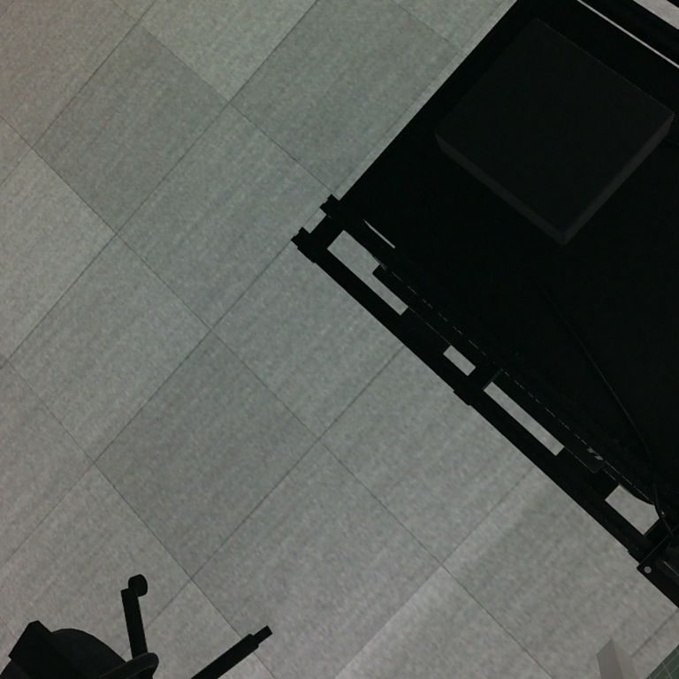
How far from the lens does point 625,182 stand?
1.154 meters

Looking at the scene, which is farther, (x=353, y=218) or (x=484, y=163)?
(x=353, y=218)

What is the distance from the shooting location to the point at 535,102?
1.140 metres

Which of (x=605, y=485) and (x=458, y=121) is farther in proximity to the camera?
(x=605, y=485)

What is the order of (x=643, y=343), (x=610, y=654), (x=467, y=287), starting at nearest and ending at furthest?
(x=643, y=343) < (x=467, y=287) < (x=610, y=654)

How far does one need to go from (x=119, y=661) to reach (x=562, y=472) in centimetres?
100.0

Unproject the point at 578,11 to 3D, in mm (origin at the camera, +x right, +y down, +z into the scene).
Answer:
(381, -524, 1213)

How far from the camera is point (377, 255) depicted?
4.002 feet

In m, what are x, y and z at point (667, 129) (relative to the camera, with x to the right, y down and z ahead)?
(0.481, -0.308, 1.117)

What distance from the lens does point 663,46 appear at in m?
1.151

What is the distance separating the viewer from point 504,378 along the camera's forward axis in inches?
63.30

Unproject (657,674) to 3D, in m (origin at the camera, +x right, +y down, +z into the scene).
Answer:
(0.457, 0.481, 1.095)

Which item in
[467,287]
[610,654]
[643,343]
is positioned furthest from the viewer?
[610,654]

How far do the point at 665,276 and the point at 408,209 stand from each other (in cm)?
40.4

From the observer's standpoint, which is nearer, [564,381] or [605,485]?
[564,381]

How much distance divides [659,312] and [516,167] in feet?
0.980

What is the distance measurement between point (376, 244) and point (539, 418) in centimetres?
59.0

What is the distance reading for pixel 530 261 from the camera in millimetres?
1176

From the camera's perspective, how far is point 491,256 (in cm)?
119.4

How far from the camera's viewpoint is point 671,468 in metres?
1.079

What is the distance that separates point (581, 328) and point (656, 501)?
0.269 meters

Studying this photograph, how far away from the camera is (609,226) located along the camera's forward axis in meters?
1.151

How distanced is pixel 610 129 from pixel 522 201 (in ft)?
0.522
